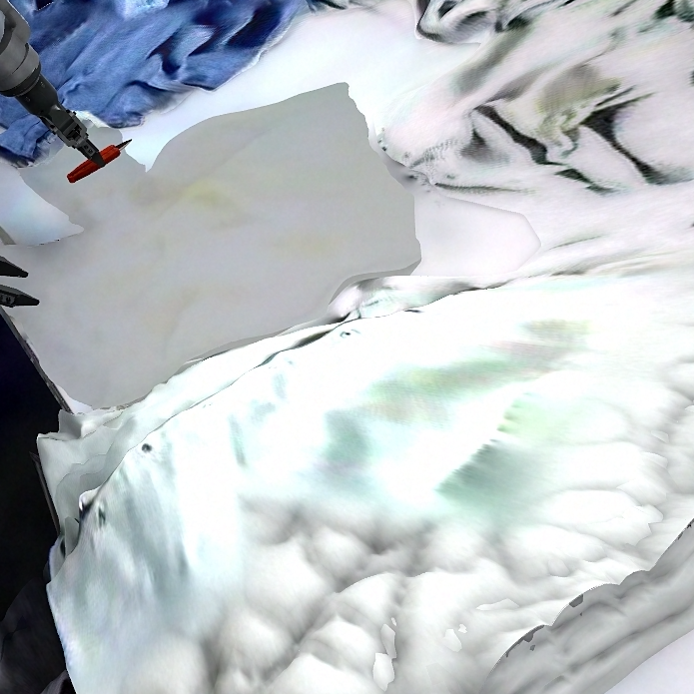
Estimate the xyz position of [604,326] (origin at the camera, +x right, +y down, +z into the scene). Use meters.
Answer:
(0.298, -0.024, 1.677)

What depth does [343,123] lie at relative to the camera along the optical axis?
2208mm

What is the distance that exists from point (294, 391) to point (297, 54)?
3.044ft

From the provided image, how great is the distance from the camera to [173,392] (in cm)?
175.0

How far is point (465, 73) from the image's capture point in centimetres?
221.3

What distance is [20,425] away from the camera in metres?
3.17

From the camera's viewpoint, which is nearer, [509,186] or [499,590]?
[499,590]

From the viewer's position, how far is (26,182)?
226.0 cm

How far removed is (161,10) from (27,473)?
1.05 m

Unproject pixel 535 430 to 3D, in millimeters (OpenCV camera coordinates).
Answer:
(200, 89, 1534)

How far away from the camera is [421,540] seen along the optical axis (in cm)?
146.3

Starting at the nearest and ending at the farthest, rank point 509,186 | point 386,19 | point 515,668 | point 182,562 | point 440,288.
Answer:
point 515,668 < point 182,562 < point 440,288 < point 509,186 < point 386,19

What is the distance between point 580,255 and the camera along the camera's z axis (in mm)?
1852

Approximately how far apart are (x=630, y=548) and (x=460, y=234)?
2.175 ft

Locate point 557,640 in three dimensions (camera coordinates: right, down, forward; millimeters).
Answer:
(197, 274, 1355)

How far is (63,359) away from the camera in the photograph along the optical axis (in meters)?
1.90

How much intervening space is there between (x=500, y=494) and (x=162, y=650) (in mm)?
382

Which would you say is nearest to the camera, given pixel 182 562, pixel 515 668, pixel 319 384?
pixel 515 668

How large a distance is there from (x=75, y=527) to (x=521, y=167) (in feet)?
2.67

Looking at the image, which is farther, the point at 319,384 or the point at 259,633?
the point at 319,384

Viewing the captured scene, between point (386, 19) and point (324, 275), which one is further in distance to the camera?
point (386, 19)

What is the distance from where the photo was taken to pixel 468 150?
206.7 centimetres

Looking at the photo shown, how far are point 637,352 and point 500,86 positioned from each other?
0.68 m
